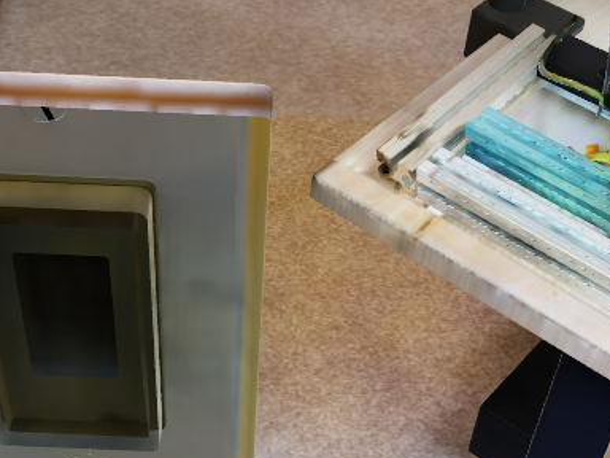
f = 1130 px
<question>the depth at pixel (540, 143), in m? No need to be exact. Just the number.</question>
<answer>0.97</answer>
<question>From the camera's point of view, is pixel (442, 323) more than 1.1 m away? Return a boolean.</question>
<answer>True</answer>
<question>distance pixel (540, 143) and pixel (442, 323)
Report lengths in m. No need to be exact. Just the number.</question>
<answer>0.88</answer>
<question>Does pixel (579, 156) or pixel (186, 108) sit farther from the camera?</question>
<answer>pixel (579, 156)</answer>
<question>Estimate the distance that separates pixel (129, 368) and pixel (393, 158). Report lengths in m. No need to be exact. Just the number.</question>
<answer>0.75</answer>
